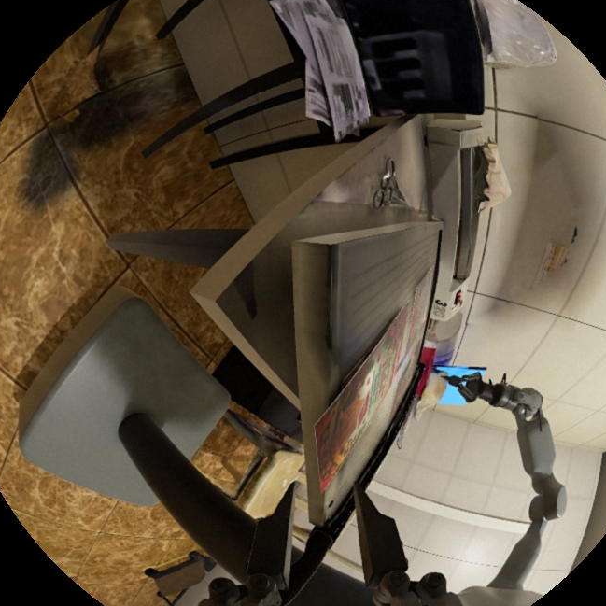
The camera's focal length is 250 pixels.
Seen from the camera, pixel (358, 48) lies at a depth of 8 in.
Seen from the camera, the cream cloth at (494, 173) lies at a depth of 13 in.
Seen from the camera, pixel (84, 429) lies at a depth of 17 in.
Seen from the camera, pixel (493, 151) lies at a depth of 13 in.
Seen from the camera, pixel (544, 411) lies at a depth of 35 in.
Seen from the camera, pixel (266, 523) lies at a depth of 3 in.
